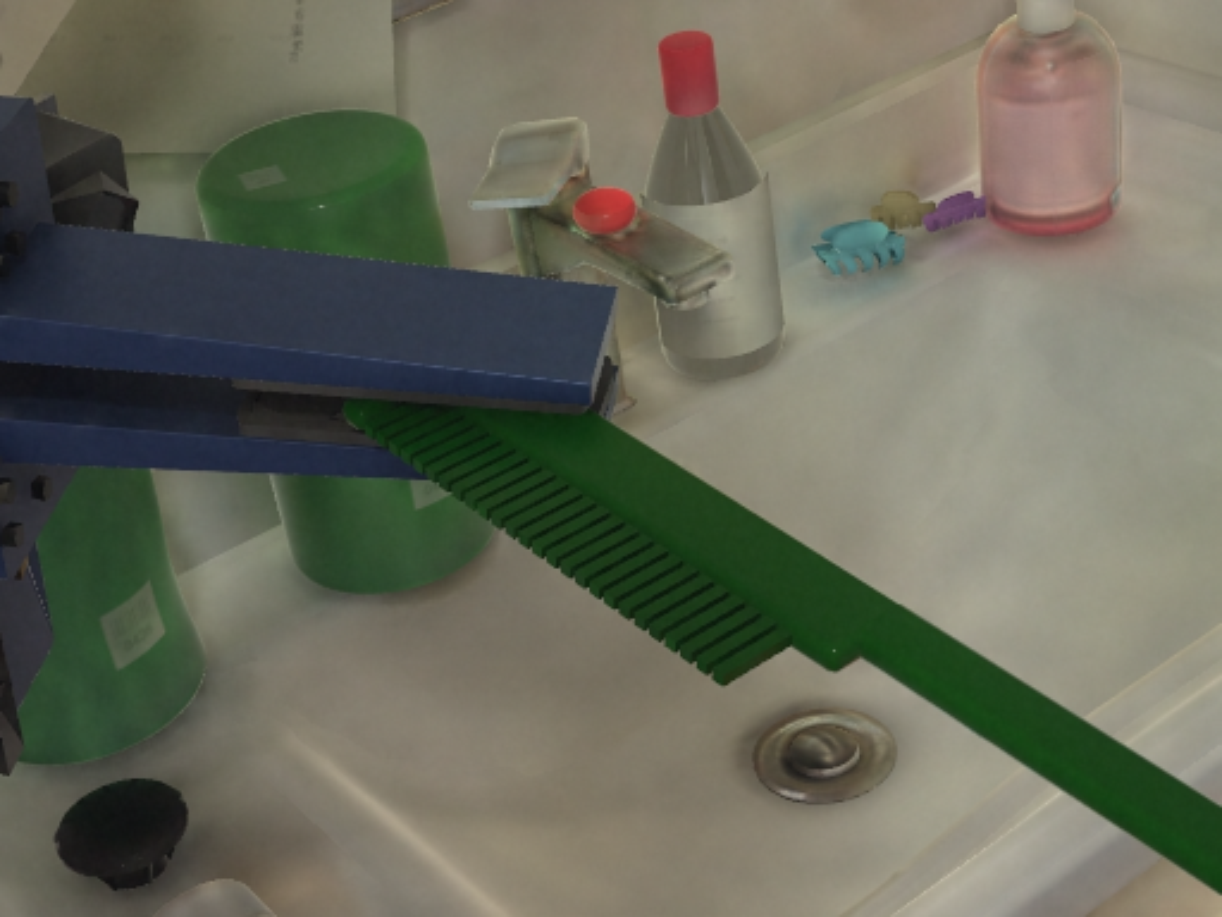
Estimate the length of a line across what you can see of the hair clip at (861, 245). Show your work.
True size ≈ 5.1 cm
Opposite edges: (816, 255), (904, 237)
Size in the image = sqrt((904 - 816)^2 + (255 - 237)^2) = 90 px
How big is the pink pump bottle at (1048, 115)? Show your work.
True size ≈ 11.1 cm
Opposite edges: (1046, 33), (1052, 236)
Size in the image = sqrt((1052 - 1046)^2 + (236 - 33)^2) = 203 px
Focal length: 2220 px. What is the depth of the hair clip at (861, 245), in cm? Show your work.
Depth = focal length * true size / size in the image = 2220 * 5.1 / 90 = 125.8 cm
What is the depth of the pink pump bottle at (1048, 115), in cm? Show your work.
Depth = focal length * true size / size in the image = 2220 * 11.1 / 203 = 121.4 cm
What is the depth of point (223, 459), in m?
0.32
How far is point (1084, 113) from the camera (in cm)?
117.5
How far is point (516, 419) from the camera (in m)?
0.31
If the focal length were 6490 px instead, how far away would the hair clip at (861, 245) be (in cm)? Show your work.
Depth = focal length * true size / size in the image = 6490 * 5.1 / 90 = 367.8 cm
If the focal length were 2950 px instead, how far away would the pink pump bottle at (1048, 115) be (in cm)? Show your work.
Depth = focal length * true size / size in the image = 2950 * 11.1 / 203 = 161.3 cm
